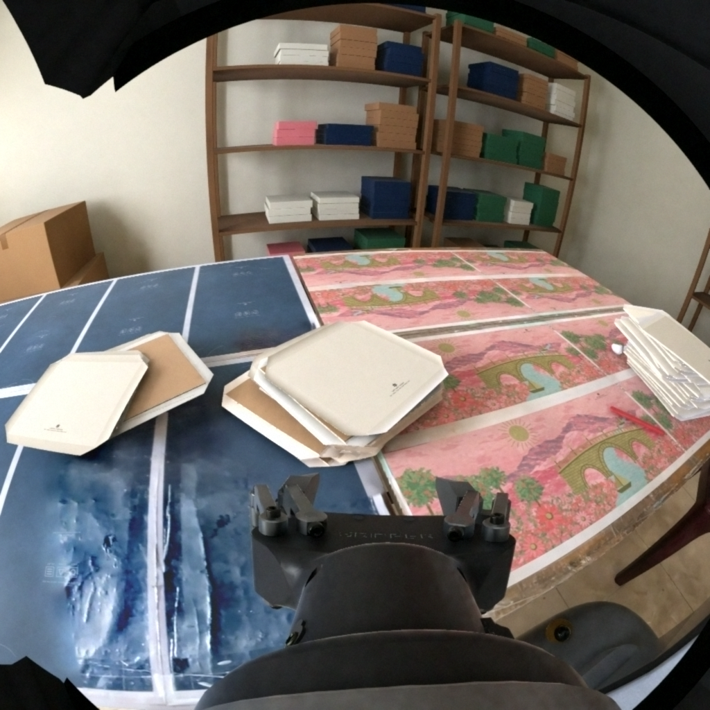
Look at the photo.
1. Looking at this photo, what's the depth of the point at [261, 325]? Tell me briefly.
71.0 centimetres or so.
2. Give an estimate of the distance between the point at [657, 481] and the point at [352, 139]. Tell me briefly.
It comes to 193.5 centimetres.
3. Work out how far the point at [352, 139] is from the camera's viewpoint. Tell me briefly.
170.3 centimetres from the camera.
